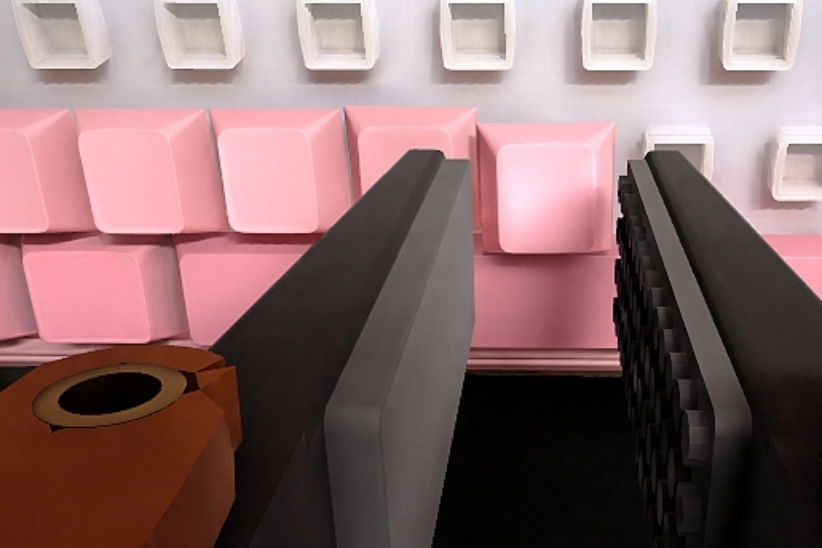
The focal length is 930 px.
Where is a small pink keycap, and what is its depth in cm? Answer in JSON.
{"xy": [125, 154], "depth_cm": 12.6}
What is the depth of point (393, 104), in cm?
13.5
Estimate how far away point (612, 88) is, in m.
0.133
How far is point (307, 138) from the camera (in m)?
0.124
